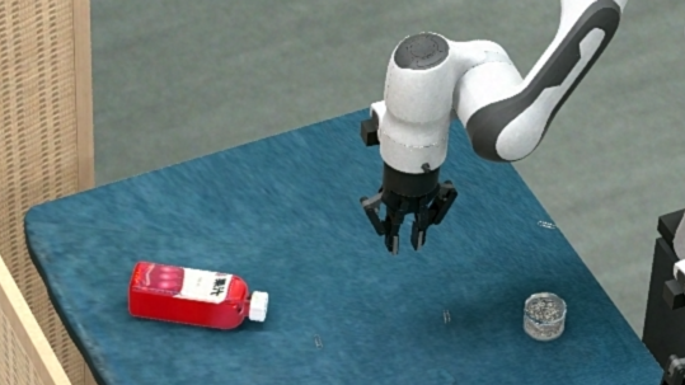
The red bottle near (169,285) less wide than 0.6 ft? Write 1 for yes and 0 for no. 1
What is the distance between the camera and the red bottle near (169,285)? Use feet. 14.9
